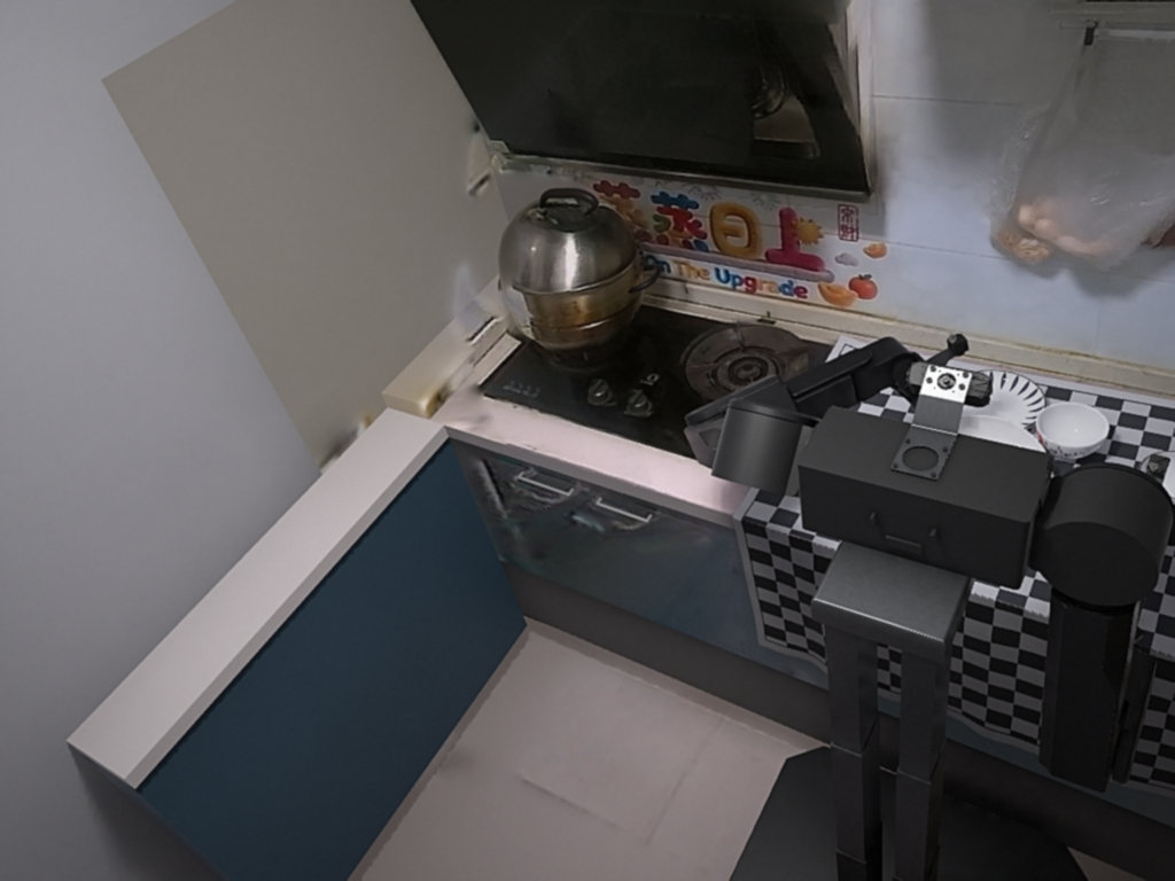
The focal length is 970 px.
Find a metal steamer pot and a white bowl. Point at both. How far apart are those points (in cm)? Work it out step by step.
Metal steamer pot: pixel (553, 278), depth: about 201.7 cm
White bowl: pixel (1083, 423), depth: about 174.9 cm
Gap across the image: about 101.0 cm
Depth gap = 201.7 - 174.9 = 26.8 cm
Total distance = sqrt(gap across the image^2 + depth gap^2) = sqrt(101.0^2 + 26.8^2) = 104.5 cm
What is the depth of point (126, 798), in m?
1.890
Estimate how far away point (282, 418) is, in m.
2.003
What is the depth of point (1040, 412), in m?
1.746
